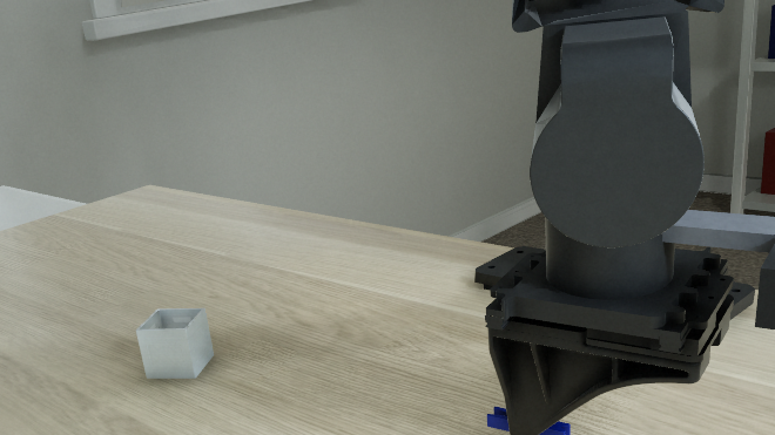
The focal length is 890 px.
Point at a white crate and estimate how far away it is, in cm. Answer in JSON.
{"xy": [160, 342], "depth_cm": 62.9}
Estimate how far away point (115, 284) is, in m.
0.85
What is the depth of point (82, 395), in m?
0.63
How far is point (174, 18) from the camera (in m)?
2.01
